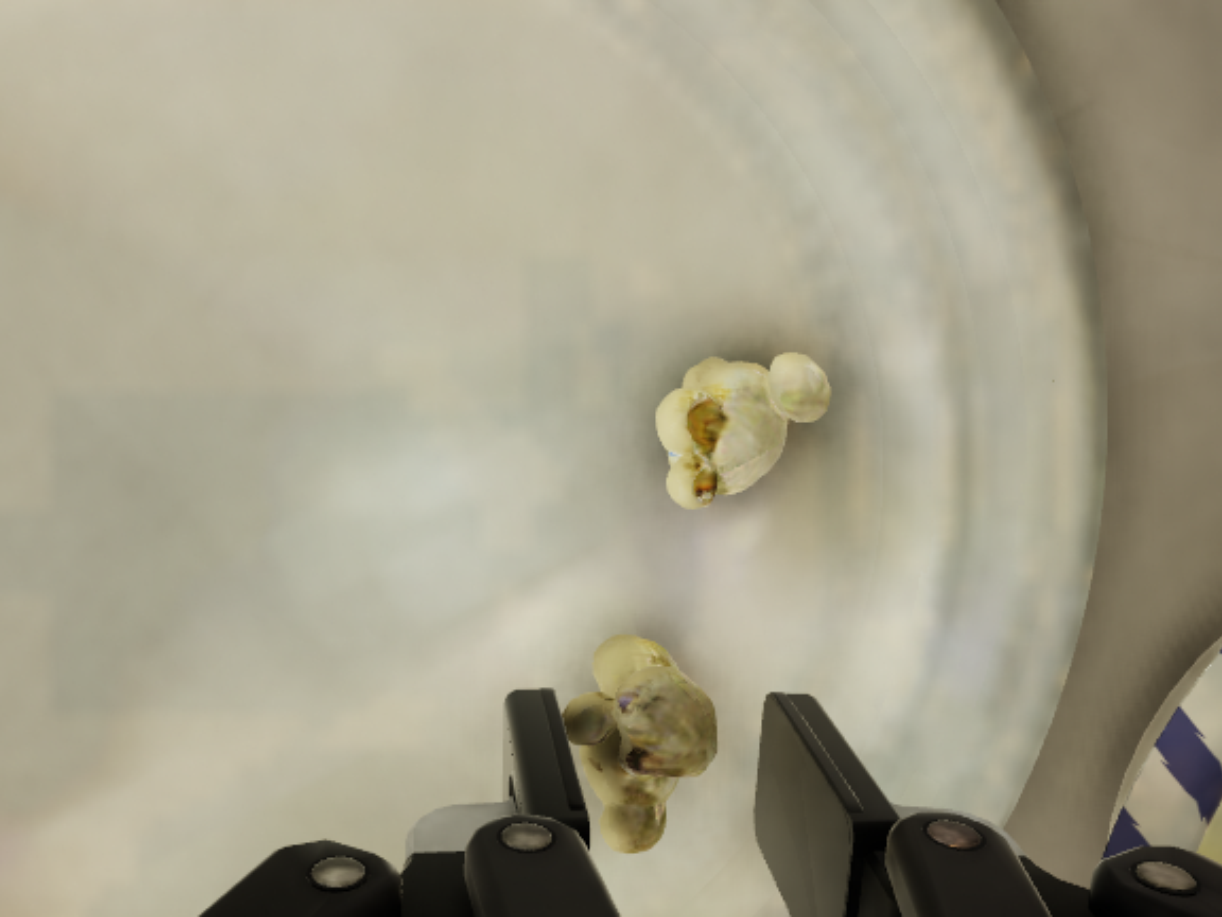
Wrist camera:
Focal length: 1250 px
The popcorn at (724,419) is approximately 1.8cm in width.
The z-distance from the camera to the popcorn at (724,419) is 17.0cm.
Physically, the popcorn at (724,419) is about 2.5cm in length.
